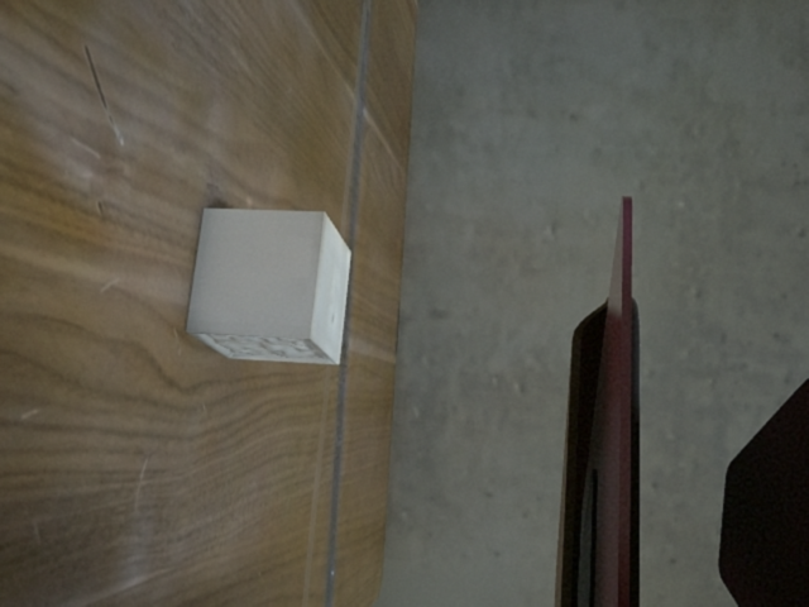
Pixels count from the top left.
Operator: So is the white cube left of the fingers, or right of them? Reply in plain English.
Robot: Relative to my fingers, the white cube is on my left.
Operator: With respect to the gripper, is the spot at pixel 274,468 located on the left or on the right? Reply in plain English.
Robot: For alignment with the spot at pixel 274,468, the direction of travel is left.
Operator: How much more must the gripper move forward for its fingers to be level with the white cube? Reply in plain English.
Robot: The white cube lies ahead of the gripper tips, along the gripper axis, by 282 mm.
Operator: How much reach is still needed along the approach axis to get level with the spot at pixel 28,584? Reply in plain English.
Robot: Along where the gripper points, the separation between its tips and the spot at pixel 28,584 is 164 mm.
Operator: fingertips—the spot at pixel 66,373 distance? Reply in plain English.
Robot: The gap from the gripper tips to the spot at pixel 66,373 is around 222 mm.
Operator: Along the hand's up/down axis, how far is the spot at pixel 28,584 from the gripper's pointing line? Reply in plain English.
Robot: For the arm to point straight at the spot at pixel 28,584, its up/down shift in the gripper's own frame is 102 mm down.
Operator: With respect to the gripper, is the spot at pixel 28,584 located on the left or on the right? Reply in plain English.
Robot: From the hand's current position, the spot at pixel 28,584 is to the left.
